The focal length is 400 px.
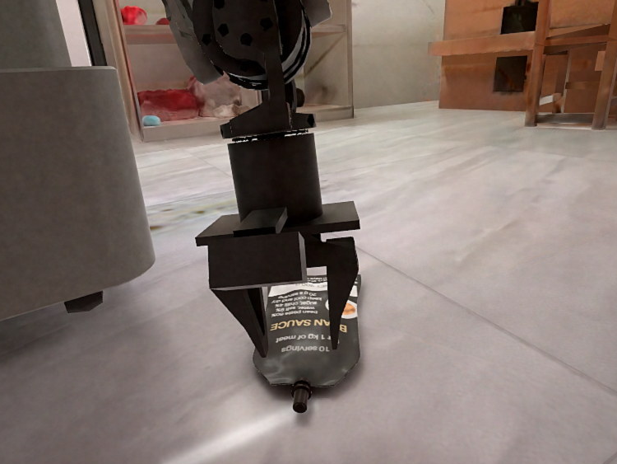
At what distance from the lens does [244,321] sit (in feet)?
0.897

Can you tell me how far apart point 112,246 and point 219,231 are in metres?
0.158

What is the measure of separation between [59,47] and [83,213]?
1.074 feet

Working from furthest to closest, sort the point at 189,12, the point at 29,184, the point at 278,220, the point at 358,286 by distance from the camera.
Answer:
the point at 358,286, the point at 29,184, the point at 189,12, the point at 278,220

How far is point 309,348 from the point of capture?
0.357 m

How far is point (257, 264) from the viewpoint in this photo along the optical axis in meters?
0.181

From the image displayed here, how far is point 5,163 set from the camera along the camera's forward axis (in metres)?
0.304

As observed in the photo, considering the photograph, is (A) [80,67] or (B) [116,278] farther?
(B) [116,278]

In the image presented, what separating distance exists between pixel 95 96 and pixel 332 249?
0.776 feet

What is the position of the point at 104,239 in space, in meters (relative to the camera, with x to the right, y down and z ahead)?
(-0.181, 0.007, 0.358)

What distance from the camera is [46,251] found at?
335mm

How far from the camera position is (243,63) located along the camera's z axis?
0.755 feet

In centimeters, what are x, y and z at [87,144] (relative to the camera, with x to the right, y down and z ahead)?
(-18.1, -7.1, 33.1)

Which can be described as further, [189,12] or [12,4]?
[12,4]

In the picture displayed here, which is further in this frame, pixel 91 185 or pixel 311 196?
pixel 91 185

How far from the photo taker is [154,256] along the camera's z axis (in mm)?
418

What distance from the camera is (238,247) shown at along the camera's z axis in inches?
7.20

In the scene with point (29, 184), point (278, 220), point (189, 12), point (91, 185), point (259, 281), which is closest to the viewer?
point (259, 281)

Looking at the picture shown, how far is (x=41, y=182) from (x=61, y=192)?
1.5 centimetres

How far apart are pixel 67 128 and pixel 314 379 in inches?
11.05

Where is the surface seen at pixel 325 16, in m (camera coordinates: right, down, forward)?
(0.010, -0.128, 0.242)

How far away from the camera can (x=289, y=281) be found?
17.8cm

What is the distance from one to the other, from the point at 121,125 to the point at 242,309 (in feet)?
0.689
